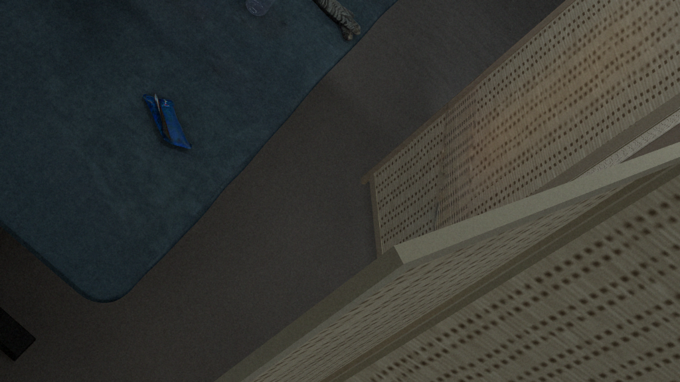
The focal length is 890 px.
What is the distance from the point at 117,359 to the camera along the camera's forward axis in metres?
2.307

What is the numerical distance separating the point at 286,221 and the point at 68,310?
0.785 metres

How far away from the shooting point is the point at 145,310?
2417 millimetres

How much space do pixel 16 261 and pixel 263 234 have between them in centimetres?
76.3

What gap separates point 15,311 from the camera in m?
2.222

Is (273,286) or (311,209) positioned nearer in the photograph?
(273,286)

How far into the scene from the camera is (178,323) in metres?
2.451

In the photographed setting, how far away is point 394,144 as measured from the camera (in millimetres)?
3285

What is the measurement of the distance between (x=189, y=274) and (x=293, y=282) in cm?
34.8

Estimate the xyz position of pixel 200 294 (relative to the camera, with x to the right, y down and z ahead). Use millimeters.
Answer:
(-398, 296, 2535)

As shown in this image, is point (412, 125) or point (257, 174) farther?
point (412, 125)

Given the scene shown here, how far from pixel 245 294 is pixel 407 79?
1.287m

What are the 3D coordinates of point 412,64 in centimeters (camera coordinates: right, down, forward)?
(29.1, -51.0, 357.0)

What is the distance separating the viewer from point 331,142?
311.0 cm

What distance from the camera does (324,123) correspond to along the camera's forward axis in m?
3.139

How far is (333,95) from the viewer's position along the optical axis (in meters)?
3.230

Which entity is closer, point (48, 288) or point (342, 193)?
point (48, 288)

